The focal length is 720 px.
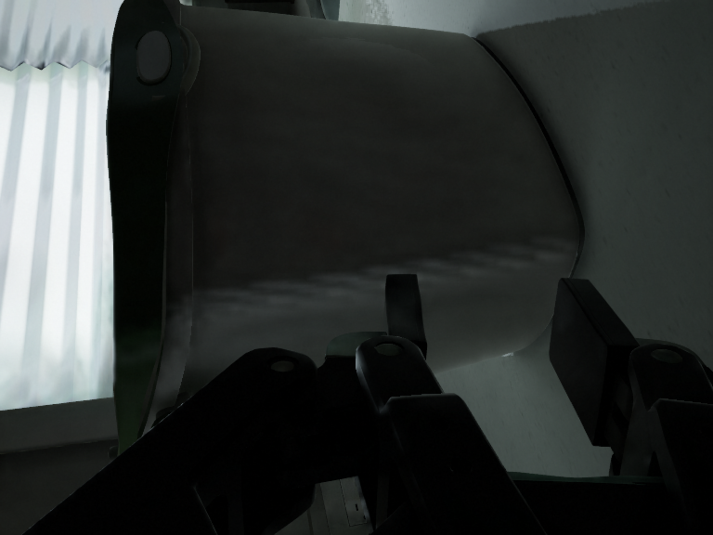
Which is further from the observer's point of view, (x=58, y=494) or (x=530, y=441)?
(x=58, y=494)

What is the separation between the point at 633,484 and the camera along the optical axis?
0.318ft

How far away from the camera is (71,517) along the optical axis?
3.32 inches

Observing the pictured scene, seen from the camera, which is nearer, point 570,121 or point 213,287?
point 213,287

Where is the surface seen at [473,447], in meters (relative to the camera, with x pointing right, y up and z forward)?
(0.015, -0.023, 0.091)

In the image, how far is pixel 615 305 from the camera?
1.083ft

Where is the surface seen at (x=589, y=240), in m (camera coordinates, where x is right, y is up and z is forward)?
(0.113, 0.013, 0.347)

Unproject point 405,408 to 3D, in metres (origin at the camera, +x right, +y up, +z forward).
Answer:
(0.007, -0.019, 0.099)

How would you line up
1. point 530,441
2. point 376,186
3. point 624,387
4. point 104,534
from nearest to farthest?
1. point 104,534
2. point 624,387
3. point 376,186
4. point 530,441

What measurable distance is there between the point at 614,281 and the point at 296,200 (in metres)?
0.150

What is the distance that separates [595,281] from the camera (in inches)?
13.62

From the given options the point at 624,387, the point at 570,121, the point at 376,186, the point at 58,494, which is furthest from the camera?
the point at 58,494

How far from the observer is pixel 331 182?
1.047 feet

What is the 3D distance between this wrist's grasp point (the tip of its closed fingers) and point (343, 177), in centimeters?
16.3

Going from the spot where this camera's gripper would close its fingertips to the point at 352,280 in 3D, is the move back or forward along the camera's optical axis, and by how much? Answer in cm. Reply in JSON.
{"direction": "forward", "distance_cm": 13.3}

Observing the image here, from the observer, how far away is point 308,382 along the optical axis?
0.117 metres

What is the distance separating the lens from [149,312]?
270mm

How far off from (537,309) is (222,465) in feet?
0.976

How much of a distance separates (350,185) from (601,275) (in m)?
0.127

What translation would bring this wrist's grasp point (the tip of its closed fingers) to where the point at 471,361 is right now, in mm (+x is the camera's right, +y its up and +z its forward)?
(35, -42, 236)

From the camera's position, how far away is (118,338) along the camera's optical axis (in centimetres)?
26.9

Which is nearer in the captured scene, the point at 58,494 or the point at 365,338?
the point at 365,338

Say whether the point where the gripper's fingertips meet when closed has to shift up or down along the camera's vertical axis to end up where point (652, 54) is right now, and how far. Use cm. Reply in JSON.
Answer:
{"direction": "up", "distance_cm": 9.6}

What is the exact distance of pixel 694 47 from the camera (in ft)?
0.860

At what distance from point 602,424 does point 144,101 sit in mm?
244

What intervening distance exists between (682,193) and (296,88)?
181 mm
